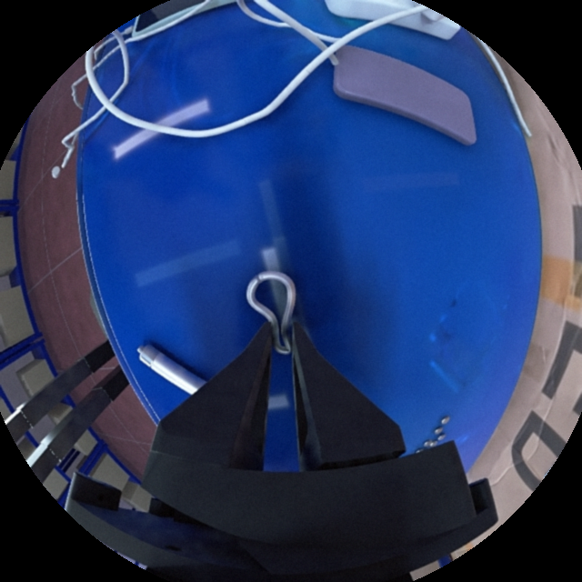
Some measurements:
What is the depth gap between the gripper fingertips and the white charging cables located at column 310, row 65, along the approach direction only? 27 mm
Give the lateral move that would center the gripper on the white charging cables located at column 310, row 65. 14 mm right
